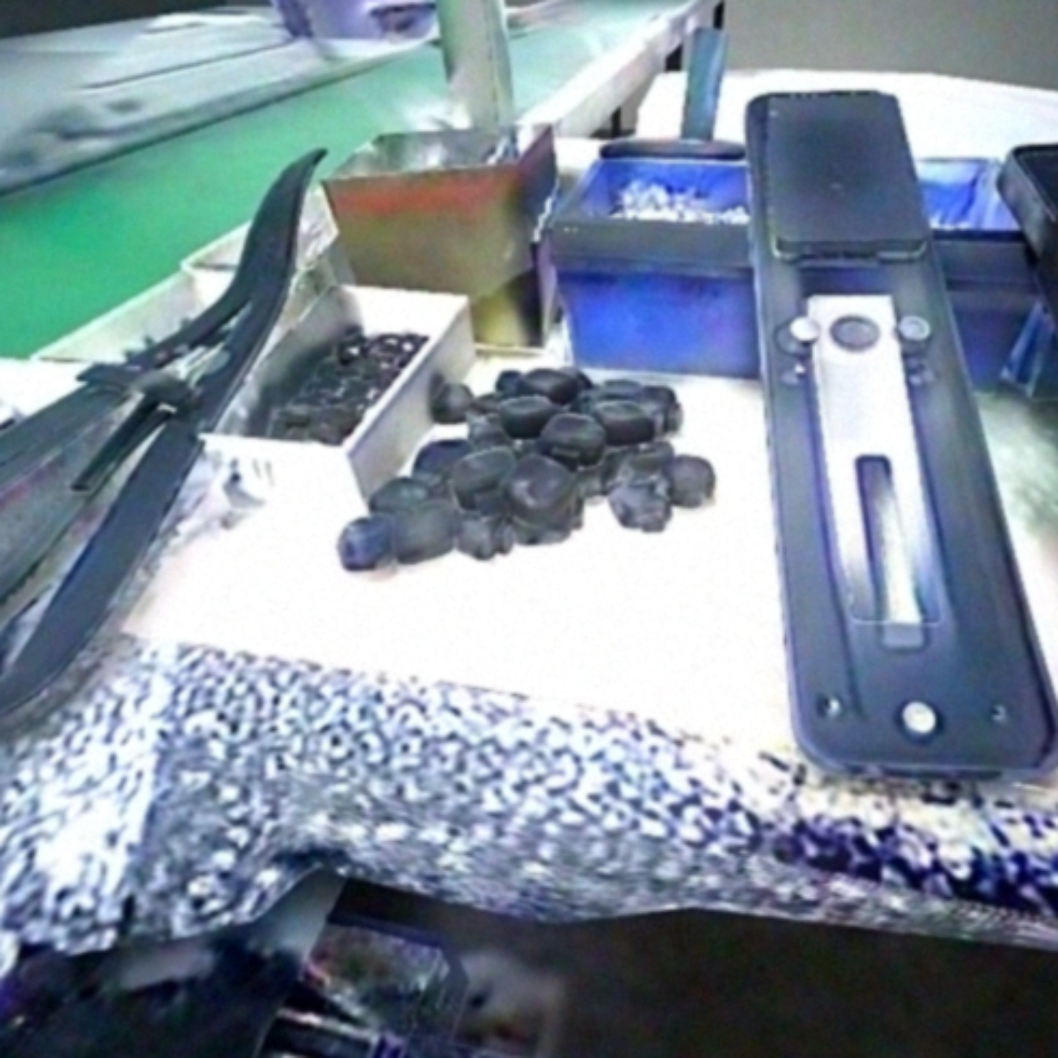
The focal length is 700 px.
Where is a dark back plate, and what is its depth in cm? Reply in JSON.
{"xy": [873, 488], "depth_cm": 24.9}
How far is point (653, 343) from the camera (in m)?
0.375
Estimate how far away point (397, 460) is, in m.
0.315
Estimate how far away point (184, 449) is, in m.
0.274
